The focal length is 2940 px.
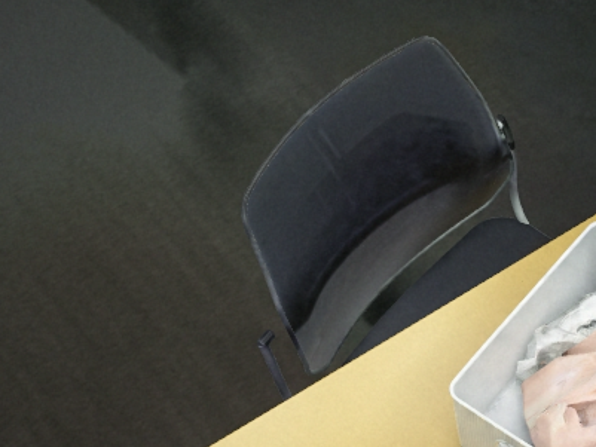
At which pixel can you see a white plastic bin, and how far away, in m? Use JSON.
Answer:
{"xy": [488, 373], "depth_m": 4.214}

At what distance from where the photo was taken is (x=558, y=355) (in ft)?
14.009

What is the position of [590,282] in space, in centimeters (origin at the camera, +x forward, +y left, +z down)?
(436.3, -43.5, 8.8)

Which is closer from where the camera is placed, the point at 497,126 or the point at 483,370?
the point at 483,370

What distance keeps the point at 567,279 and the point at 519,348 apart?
124mm

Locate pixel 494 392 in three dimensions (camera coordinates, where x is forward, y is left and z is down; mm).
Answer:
(4266, -284, 246)

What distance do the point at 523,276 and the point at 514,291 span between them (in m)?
0.030

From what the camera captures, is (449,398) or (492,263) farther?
(492,263)

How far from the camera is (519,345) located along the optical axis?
13.980ft

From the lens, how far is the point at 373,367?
14.209 feet

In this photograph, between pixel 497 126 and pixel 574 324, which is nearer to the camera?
pixel 574 324

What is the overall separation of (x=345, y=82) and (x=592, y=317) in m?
0.518

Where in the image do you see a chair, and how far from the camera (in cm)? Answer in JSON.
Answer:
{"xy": [419, 94], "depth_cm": 447.5}

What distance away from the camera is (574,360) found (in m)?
4.224

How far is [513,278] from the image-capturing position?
441.3cm

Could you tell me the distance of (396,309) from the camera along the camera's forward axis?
15.291ft

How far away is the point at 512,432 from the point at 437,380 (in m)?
0.141

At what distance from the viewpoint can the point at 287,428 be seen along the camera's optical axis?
427.6cm

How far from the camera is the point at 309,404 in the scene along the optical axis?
14.100 feet
